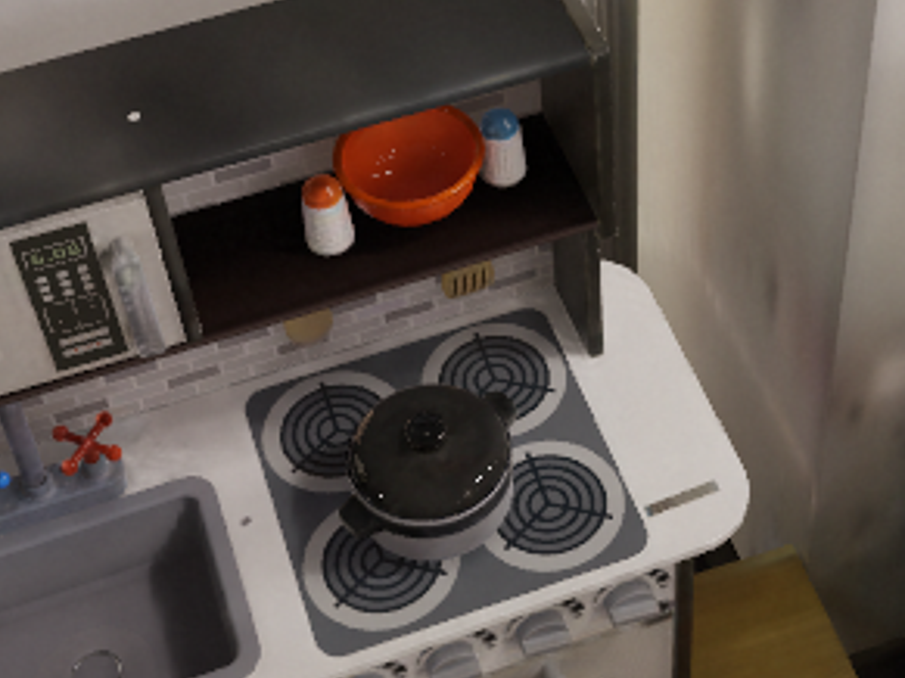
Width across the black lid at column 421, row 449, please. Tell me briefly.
0.4 feet or so.

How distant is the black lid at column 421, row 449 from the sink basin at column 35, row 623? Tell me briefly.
Around 1.1 feet, point to point.

